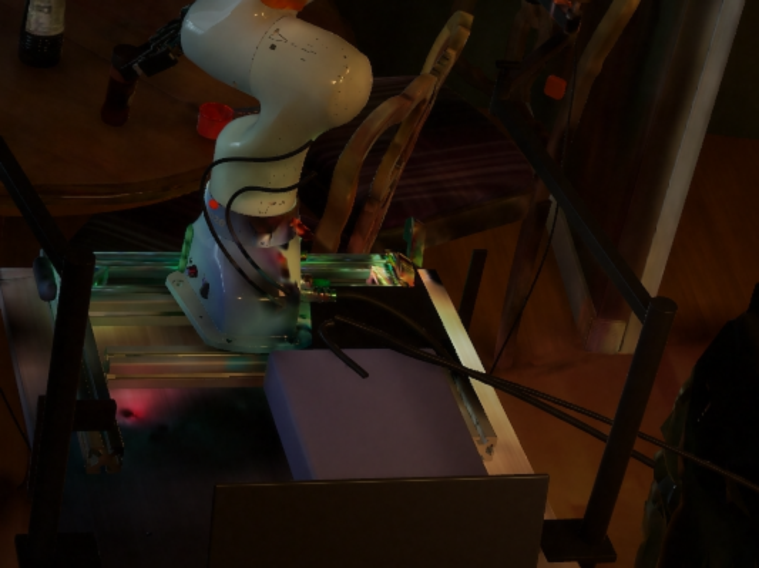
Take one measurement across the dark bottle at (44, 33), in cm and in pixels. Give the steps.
Actual size: about 6.6 cm
Opposite edges: (19, 31), (63, 35)
Size in pixels = sqrt((63 - 19)^2 + (35 - 31)^2) = 44 px
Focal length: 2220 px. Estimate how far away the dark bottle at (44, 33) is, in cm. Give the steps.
Distance = focal length * actual size / size in pixels = 2220 * 6.6 / 44 = 333.0 cm
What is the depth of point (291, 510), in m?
2.245
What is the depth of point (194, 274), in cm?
283.1
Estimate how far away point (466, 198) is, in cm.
396.5
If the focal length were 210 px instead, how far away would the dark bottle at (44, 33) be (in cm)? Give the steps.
Distance = focal length * actual size / size in pixels = 210 * 6.6 / 44 = 31.5 cm
